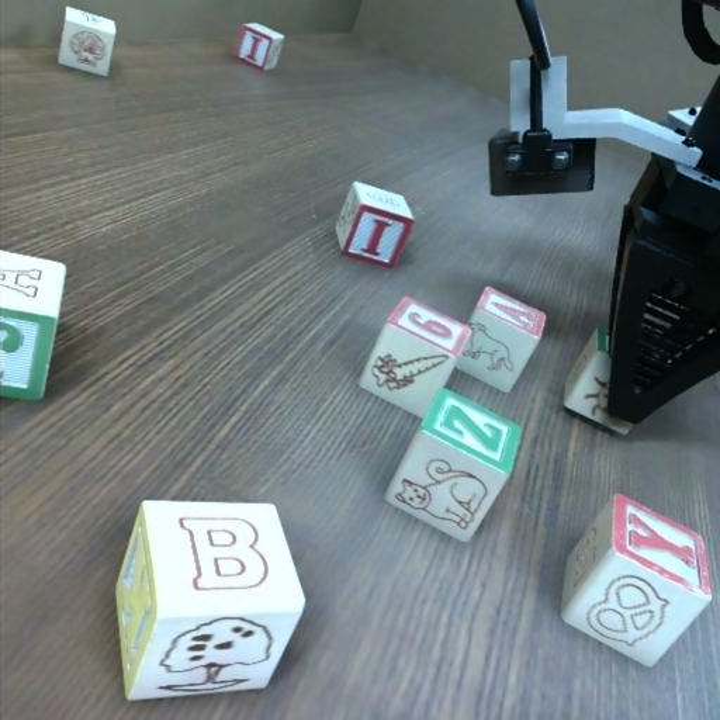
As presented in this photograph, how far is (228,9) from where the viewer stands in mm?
709

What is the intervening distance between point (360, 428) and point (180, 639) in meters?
0.129

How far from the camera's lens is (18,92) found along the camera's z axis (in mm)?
415

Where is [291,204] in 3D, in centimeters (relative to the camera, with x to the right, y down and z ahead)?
(-3.8, -8.7, 42.4)

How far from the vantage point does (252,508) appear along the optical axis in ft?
0.563

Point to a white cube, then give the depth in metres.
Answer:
[243, 588], 0.152 metres

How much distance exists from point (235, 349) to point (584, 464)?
0.476ft

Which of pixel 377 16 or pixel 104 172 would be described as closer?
pixel 104 172

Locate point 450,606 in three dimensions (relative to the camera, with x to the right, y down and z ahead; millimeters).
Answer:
(25, 69, 211)

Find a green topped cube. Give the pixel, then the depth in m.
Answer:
(457,459), 0.224 m

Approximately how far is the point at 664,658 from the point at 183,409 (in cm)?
16.4

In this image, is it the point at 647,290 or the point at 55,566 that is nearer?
the point at 55,566

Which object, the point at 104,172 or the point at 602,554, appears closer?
the point at 602,554

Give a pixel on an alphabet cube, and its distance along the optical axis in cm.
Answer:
(618, 577), 21.1 cm

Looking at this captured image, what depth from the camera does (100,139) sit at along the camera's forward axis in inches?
15.77

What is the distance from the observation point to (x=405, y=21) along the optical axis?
1.031 m

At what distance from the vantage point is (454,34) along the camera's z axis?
40.20 inches

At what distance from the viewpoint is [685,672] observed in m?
0.224

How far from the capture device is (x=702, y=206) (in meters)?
0.251

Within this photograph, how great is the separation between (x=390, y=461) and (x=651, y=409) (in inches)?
4.88
